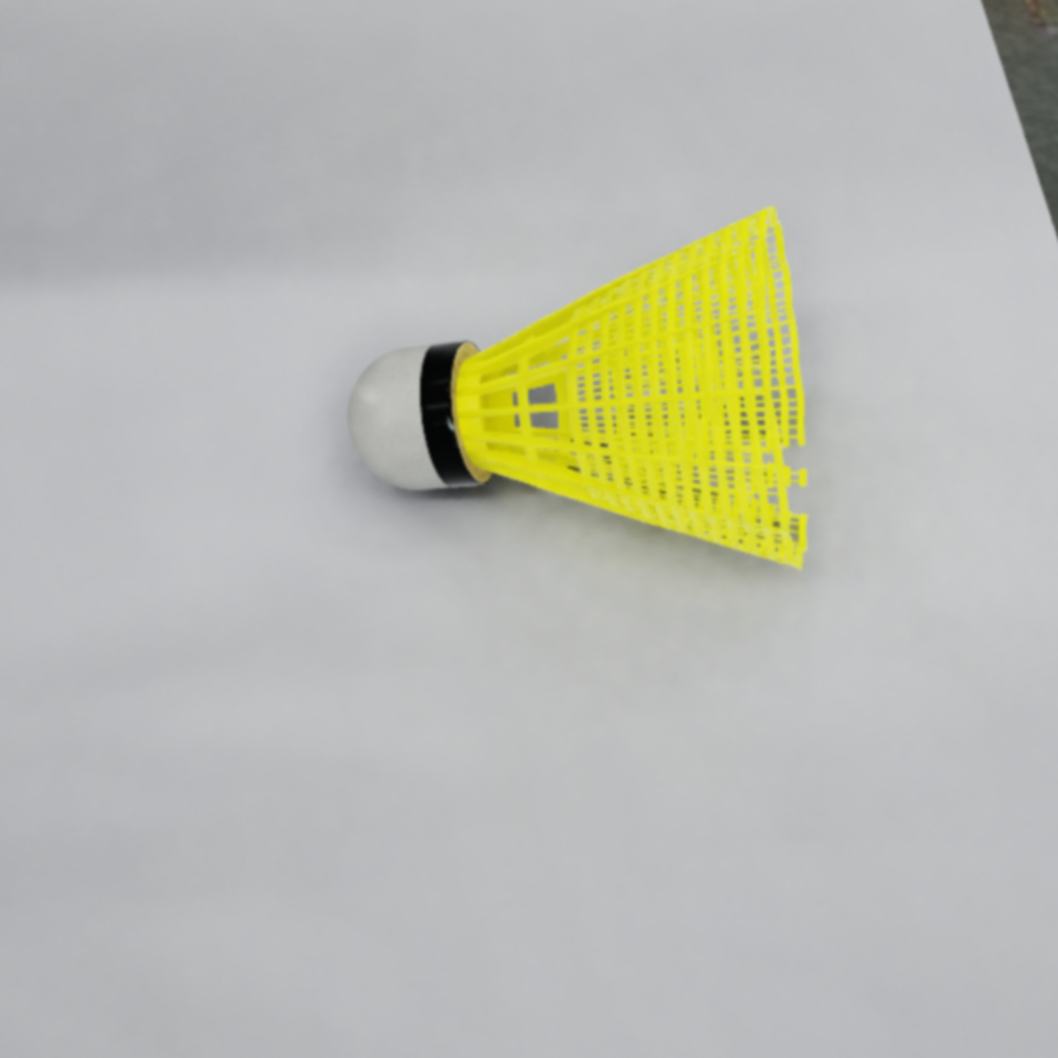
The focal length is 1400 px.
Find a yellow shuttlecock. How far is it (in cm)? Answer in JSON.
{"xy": [465, 404], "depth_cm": 23.5}
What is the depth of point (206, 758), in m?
0.23
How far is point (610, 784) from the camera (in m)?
0.23
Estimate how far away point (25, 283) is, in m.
0.27
